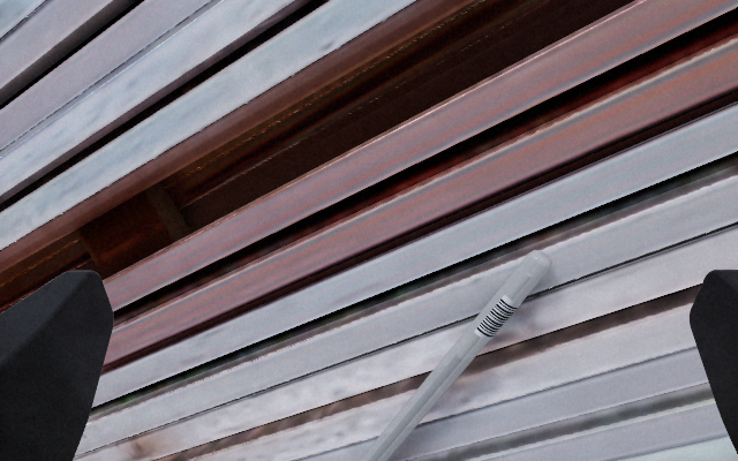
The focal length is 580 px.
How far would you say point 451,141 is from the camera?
0.203 meters

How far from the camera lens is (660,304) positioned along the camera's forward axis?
0.208m

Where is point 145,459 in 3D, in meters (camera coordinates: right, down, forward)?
(-0.114, 0.117, 0.299)

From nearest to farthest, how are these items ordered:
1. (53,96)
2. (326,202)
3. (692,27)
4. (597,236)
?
(692,27) < (597,236) < (326,202) < (53,96)

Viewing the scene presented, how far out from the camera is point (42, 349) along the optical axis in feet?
0.226

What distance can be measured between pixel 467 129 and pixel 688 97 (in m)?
0.068

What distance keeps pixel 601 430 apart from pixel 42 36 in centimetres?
27.1

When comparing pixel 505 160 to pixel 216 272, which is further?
pixel 216 272

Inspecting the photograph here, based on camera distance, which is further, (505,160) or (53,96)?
(53,96)

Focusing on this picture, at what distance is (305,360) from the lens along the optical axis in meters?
0.251

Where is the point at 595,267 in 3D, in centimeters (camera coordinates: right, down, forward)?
(7.9, 1.3, 20.3)

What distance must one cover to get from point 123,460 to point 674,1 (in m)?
0.316

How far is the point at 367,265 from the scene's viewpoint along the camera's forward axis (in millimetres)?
228

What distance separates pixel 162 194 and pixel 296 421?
178 mm

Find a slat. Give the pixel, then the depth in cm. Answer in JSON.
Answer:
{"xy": [456, 173], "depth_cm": 20.6}

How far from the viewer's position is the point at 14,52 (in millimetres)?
244

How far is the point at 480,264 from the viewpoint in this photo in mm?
228

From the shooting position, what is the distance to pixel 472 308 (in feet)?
0.724
